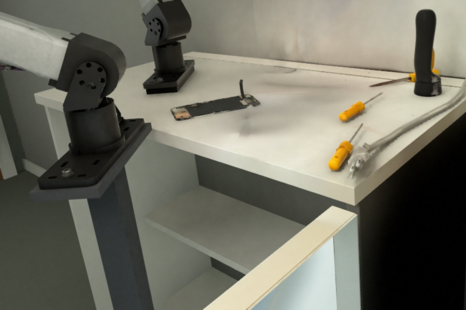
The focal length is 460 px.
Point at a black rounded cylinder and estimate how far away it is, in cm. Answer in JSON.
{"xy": [425, 28], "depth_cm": 73.2}
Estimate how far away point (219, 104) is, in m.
0.81
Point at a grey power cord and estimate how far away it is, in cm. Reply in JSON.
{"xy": [362, 154], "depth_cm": 50.6}
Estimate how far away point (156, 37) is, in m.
0.93
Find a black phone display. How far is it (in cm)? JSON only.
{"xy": [187, 113], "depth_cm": 77.8}
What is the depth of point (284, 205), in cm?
117.4
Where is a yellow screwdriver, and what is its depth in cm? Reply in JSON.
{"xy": [347, 148], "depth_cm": 56.5}
